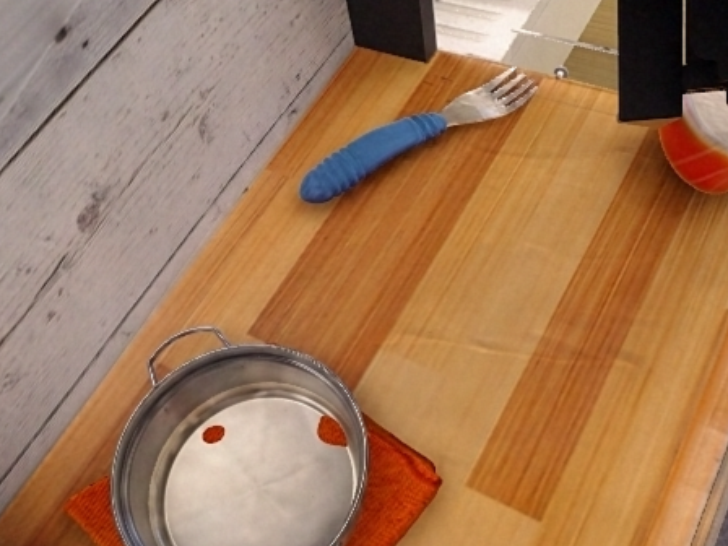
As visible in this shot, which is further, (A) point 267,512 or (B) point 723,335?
(B) point 723,335

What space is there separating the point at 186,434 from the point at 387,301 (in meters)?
0.107

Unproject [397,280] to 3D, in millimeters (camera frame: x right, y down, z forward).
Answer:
(15, 3, 356)

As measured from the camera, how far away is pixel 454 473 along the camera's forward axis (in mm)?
301

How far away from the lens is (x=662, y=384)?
310mm

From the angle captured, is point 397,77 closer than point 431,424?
No

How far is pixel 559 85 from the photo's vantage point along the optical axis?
1.344ft

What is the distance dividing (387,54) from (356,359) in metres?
0.196

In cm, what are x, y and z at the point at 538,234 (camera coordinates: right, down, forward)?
(8.0, -1.7, 35.9)

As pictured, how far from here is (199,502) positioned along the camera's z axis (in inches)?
11.84

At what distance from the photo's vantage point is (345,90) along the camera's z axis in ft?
1.422

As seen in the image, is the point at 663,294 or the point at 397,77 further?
the point at 397,77

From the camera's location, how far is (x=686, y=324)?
32.3 cm

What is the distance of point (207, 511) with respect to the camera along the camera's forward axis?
299mm

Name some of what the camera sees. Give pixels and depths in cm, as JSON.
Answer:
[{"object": "fork", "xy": [364, 153], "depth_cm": 38.2}, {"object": "silver metal pot", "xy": [163, 494], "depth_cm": 30.5}]

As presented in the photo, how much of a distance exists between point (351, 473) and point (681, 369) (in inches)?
5.44

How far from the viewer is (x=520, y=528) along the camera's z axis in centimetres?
28.5

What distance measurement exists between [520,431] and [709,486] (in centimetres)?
6.9
